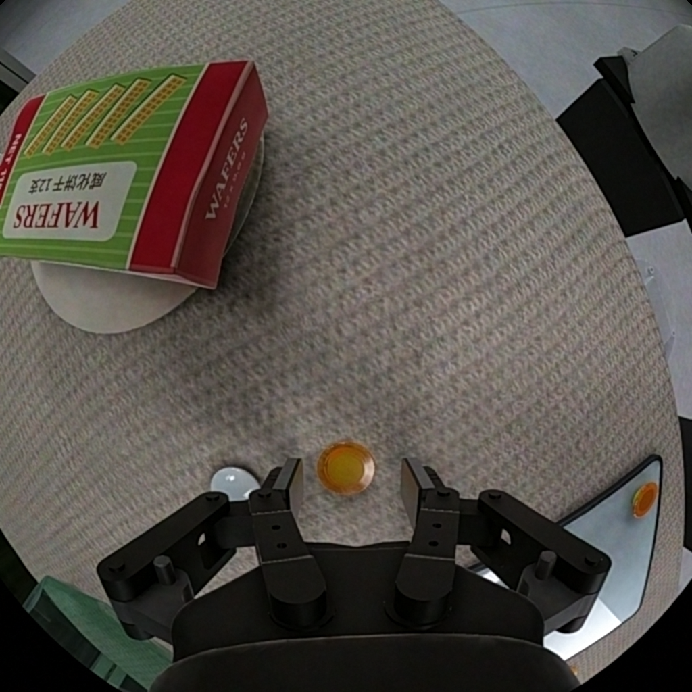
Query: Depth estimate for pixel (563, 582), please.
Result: Roughly 60 mm.
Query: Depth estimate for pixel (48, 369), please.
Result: Roughly 165 mm.
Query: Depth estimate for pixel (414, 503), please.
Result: Roughly 123 mm.
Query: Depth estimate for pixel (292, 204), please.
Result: Roughly 162 mm.
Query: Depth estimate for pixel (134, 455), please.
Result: Roughly 169 mm.
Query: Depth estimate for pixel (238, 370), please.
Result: Roughly 167 mm.
